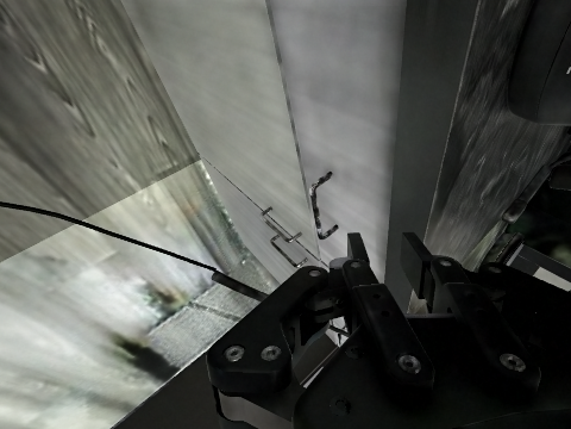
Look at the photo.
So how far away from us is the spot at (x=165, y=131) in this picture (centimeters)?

Around 93.3 centimeters

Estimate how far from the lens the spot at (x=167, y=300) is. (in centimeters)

Around 128.4 centimeters

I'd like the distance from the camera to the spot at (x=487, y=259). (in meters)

Around 0.549 meters

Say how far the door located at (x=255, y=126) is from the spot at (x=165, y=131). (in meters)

Around 0.595 meters

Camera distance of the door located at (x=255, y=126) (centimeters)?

Around 44.1 centimeters

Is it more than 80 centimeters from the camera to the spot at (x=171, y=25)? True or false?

False

